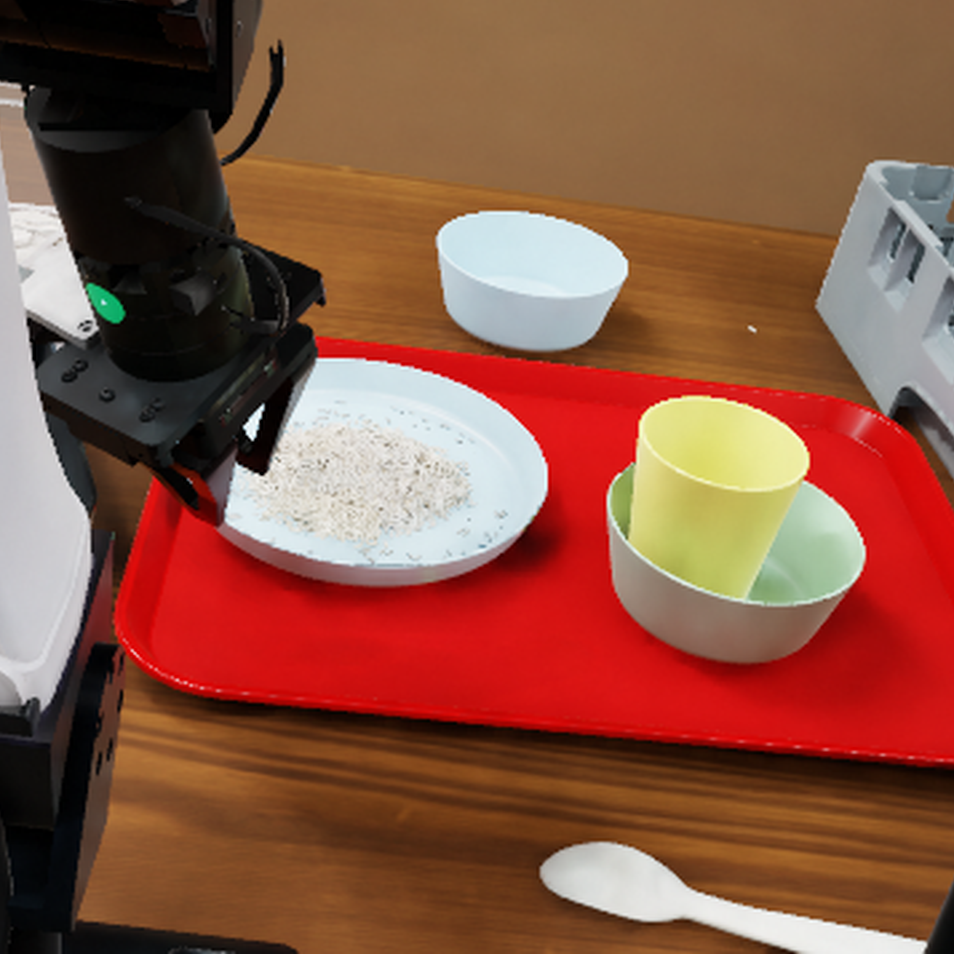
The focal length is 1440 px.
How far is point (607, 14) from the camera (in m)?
1.035
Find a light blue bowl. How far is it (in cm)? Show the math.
Location: (487, 265)
Opposite edges: (444, 281), (621, 281)
Size in pixels = 621 - 444 = 177 px
Actual size ~ 11.5 cm
Distance from the camera = focal length * actual size / size in pixels = 1440 * 11.5 / 177 = 93.6 cm
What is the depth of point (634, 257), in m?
1.030
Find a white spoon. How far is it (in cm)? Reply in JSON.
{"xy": [575, 872], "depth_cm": 53.2}
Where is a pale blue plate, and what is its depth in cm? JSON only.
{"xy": [495, 434], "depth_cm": 77.2}
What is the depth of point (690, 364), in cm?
90.4
